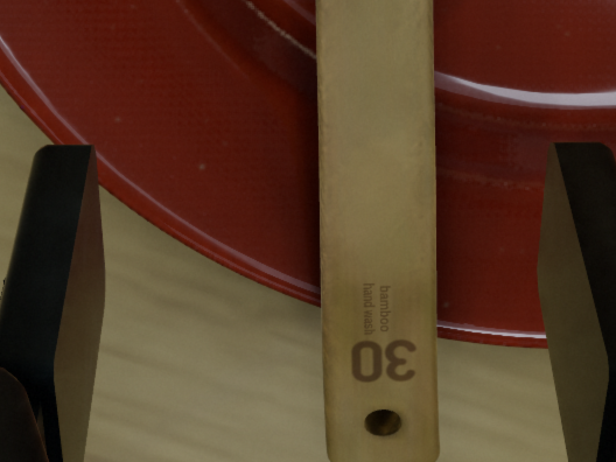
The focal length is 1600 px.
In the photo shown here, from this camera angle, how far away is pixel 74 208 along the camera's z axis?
0.521ft

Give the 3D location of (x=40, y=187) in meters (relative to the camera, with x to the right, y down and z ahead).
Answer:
(-0.027, -0.004, 0.162)

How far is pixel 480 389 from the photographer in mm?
374

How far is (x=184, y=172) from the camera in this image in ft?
1.01

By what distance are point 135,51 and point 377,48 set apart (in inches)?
1.89

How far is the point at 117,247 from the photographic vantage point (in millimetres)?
349

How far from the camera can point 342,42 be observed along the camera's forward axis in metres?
0.28

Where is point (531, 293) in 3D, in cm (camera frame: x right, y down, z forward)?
(4.5, 1.3, 32.6)

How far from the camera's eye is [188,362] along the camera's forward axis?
369mm

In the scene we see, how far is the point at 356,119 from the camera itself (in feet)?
0.93

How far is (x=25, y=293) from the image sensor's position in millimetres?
148

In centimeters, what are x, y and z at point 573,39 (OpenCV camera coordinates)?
(5.2, -3.7, 30.9)

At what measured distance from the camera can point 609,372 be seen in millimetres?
142
